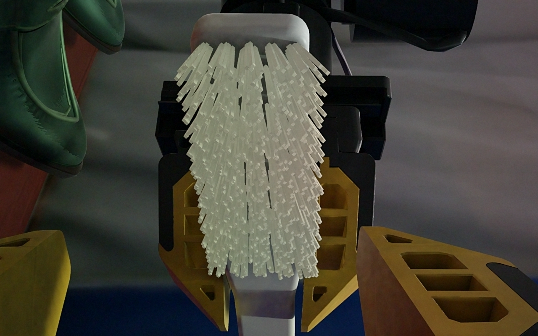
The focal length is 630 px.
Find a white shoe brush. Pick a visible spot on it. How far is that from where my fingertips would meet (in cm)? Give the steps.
Where the fingertips would meet: pixel (214, 251), depth ≈ 15.6 cm
White shoe brush: pixel (253, 85), depth ≈ 14.9 cm
Ahead = object depth − fingertip depth = 14.9 − 15.6 = -0.7 cm
Right of the fingertips ≈ 1.0 cm
Down from the fingertips ≈ -4.0 cm
Total distance = √(ahead² + right² + down²) = √((-0.7)² + 1.0² + (-4.0)²) = 4.2 cm
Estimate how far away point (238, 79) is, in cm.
14.7
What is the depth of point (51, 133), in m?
0.388
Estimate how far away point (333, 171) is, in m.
0.244
